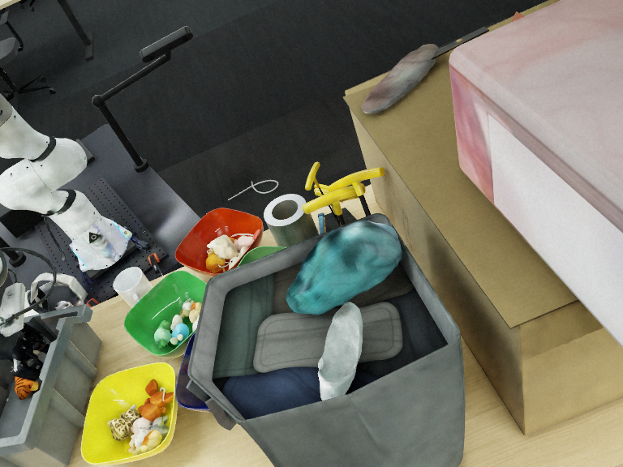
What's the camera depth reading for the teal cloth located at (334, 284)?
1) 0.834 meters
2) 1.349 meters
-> 1
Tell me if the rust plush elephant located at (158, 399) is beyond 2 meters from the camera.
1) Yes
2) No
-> 2
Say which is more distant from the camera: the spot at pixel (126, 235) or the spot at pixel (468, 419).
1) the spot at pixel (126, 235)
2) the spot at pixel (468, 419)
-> 1
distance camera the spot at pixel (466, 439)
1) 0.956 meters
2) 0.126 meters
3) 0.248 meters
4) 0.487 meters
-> 1
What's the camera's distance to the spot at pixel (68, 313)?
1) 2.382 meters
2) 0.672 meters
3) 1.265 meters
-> 3
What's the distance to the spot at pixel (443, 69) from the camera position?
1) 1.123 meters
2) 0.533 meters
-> 1
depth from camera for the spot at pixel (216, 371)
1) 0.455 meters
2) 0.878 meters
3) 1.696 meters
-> 2
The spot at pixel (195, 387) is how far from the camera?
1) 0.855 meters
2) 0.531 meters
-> 1
